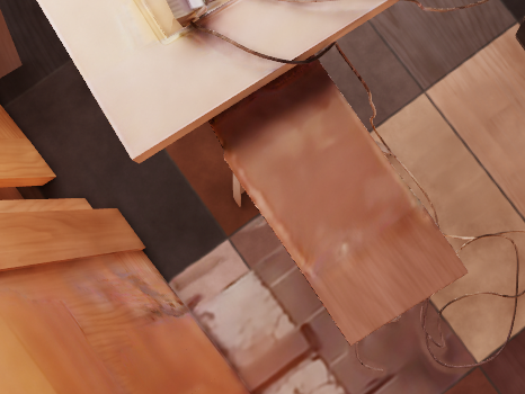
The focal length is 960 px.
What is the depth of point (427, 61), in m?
2.46
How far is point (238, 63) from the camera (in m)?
1.50
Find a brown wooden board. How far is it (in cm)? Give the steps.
Position in the image: (336, 177)
Opposite edges: (259, 87), (409, 309)
Apparent size = √((409 - 259)² + (309 - 87)²) = 268 px
Real size ≈ 41.9 cm
Depth = focal length × real size / apparent size = 960 × 41.9 / 268 = 150.1 cm
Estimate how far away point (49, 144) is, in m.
2.42
